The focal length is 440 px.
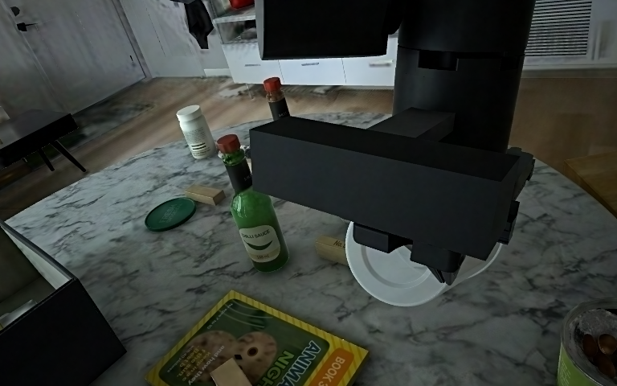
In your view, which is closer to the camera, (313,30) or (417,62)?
(313,30)

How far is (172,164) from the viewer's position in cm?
88.3

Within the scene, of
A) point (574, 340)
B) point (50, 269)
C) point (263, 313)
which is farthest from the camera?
point (50, 269)

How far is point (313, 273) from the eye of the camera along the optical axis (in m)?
0.52

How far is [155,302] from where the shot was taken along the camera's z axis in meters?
0.55

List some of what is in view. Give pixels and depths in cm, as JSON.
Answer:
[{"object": "can", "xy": [577, 371], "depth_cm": 30.6}, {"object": "almond", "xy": [599, 363], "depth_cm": 31.2}, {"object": "brown sauce bottle", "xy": [272, 97], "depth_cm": 60.5}, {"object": "green round lid", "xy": [161, 217], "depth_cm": 70.8}, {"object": "white bottle", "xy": [196, 138], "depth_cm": 84.4}, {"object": "green bottle", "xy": [253, 233], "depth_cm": 50.8}]

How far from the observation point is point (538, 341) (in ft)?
1.27

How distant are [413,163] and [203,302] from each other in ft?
1.47

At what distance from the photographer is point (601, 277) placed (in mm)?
427

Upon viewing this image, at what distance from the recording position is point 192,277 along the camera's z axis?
570mm

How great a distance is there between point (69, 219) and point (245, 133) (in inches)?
14.57

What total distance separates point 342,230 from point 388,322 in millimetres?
165

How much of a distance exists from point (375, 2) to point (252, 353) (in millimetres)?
364

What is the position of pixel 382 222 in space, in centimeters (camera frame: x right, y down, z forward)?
(2.4, 1.0, 14.4)

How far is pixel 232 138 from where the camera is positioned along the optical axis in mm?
466

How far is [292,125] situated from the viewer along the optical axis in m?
0.17

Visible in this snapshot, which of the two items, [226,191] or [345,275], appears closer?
[345,275]

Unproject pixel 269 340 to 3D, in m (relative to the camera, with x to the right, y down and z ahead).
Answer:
(-0.039, 0.149, 0.443)
